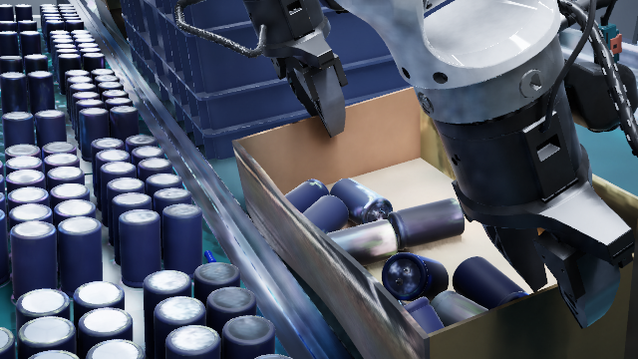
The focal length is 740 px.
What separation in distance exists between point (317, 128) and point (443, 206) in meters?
0.179

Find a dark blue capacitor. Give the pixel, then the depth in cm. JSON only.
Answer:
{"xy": [29, 261], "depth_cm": 59.7}

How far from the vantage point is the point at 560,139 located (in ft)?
1.195

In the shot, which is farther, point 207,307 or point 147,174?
point 147,174

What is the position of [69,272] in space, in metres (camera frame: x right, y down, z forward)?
(-0.210, 0.078, 0.617)

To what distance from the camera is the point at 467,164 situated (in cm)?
38.0

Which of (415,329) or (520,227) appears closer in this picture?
(520,227)

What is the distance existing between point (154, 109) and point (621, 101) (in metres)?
0.902

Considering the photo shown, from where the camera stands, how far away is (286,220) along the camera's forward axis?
0.620 meters

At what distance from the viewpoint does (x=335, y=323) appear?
581 mm

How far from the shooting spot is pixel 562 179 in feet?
1.230

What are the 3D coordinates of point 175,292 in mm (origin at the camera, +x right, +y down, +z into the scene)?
(-103, 81, 527)

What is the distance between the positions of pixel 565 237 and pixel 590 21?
0.365 feet

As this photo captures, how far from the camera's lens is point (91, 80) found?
3.459ft

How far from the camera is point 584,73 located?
1.262 feet

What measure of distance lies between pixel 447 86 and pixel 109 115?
2.292 ft

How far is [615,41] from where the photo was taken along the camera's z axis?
1.298 ft

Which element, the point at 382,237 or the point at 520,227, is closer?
the point at 520,227
